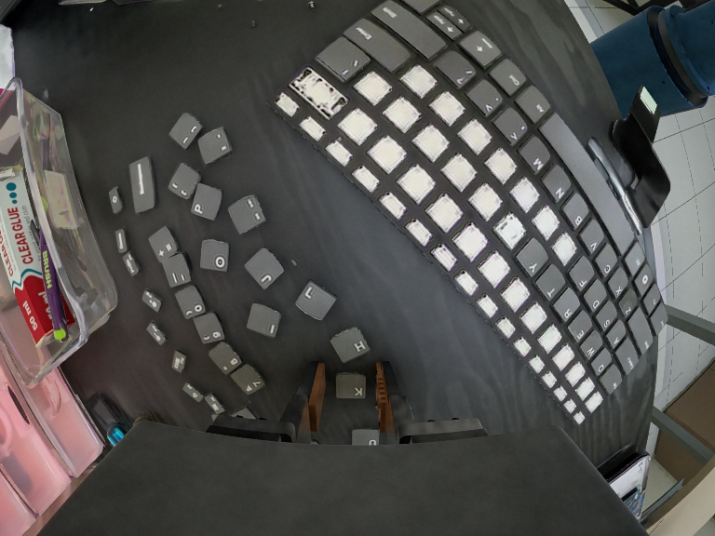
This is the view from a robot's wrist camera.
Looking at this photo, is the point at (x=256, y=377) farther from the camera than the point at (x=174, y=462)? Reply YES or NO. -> YES
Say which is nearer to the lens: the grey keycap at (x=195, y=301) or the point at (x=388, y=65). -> point at (x=388, y=65)
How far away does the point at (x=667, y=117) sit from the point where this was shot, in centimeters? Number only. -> 78.8
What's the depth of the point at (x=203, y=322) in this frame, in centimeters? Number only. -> 15.1
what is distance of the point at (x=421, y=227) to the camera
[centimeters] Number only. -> 14.3
